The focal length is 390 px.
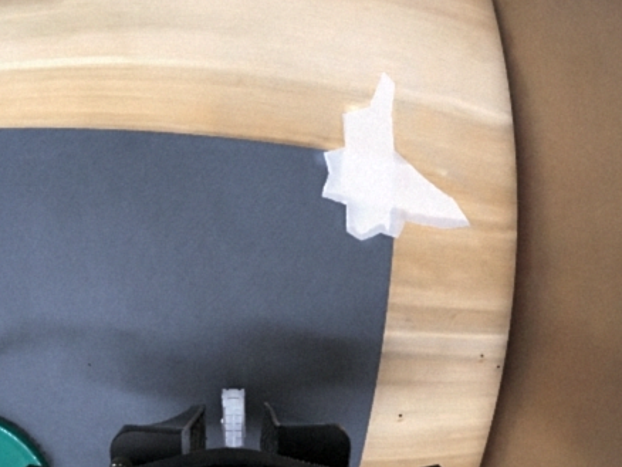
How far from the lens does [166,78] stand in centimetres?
19.8

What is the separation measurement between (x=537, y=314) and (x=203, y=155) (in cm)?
21.1

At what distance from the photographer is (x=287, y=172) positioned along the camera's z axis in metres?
0.205

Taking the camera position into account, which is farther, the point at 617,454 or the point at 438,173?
the point at 438,173

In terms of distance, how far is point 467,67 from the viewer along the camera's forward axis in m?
0.235

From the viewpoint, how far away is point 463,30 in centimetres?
23.8

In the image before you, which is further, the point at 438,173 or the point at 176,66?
the point at 438,173

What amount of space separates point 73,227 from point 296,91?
0.479 feet

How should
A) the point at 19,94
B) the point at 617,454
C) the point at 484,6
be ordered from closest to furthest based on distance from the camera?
the point at 617,454 → the point at 19,94 → the point at 484,6

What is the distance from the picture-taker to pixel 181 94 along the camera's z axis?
199 mm

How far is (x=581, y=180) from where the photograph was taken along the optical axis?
0.177 m

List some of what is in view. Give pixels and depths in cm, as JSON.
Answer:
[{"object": "white connector", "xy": [229, 425], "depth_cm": 17.2}]

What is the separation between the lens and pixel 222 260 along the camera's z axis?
0.195 meters

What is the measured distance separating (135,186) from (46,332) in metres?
0.098

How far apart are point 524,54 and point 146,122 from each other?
9.67 inches

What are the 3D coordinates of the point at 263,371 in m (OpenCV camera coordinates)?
(-0.024, 0.073, 0.195)

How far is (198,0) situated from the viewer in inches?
8.07

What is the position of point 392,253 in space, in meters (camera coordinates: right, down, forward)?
(0.045, 0.011, 0.213)
